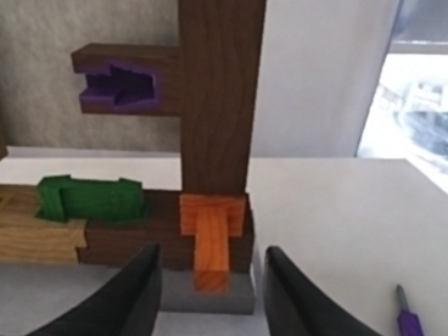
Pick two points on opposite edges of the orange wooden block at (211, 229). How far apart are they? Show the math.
Physical size: about 4.1 cm
Edges: (209, 292), (213, 194)
Size in the image = sqrt((213 - 209)^2 + (292 - 194)^2) = 98 px
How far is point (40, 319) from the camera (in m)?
0.170
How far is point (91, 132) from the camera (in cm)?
16.8
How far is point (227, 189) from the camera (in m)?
0.141
